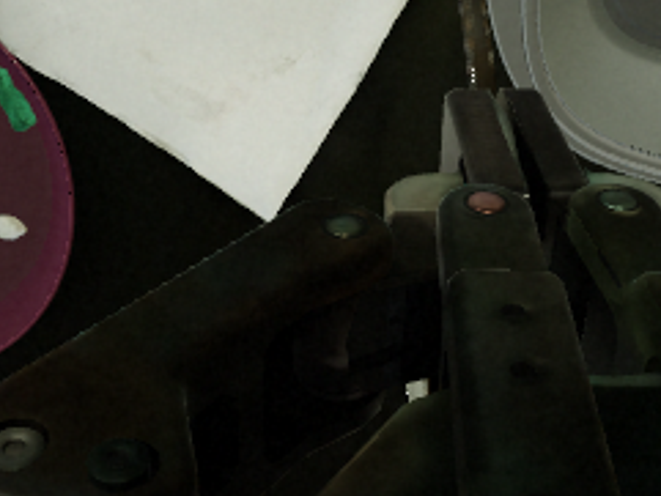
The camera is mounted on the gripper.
**Question:** Please report the distance between the lens and the point at (338, 168).
**Answer:** 43.5 centimeters.

**Question:** Tell me how far it is between the point at (415, 442) and the point at (182, 401).
**Answer:** 2.1 centimeters.

**Question:** what is distance of the point at (182, 401) to the camera
**Answer:** 9.5 centimeters.

